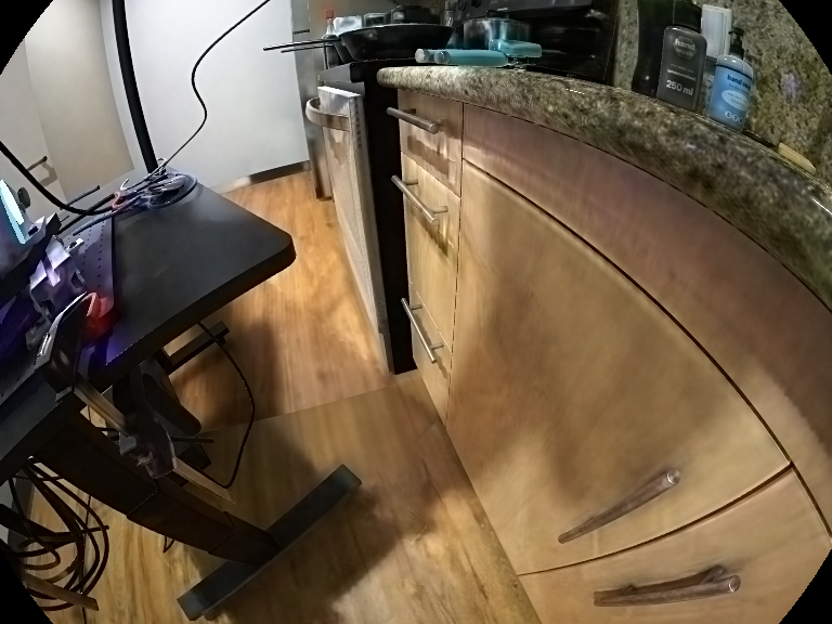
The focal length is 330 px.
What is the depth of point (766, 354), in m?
0.093
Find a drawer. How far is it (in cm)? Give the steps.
Location: (424, 194)
Opposite edges: (422, 168), (452, 344)
Size in pixels = sqrt((452 - 422)^2 + (344 - 168)^2) = 179 px
Real size: about 29.9 cm
Depth = focal length * real size / size in pixels = 330 * 29.9 / 179 = 55.1 cm
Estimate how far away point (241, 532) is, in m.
0.437
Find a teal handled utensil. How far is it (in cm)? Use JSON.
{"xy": [504, 48], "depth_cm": 34.8}
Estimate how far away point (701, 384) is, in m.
0.136
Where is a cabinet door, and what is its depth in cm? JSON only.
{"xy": [585, 399], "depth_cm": 25.2}
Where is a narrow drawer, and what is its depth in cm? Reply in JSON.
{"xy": [438, 373], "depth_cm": 72.7}
